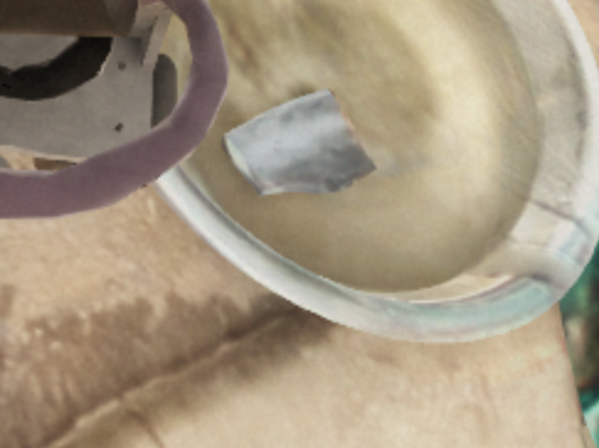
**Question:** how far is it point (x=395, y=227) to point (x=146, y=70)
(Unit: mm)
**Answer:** Around 311 mm

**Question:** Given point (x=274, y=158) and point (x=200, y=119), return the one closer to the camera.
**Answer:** Point (x=200, y=119)

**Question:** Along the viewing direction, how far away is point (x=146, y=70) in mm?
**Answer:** Around 208 mm

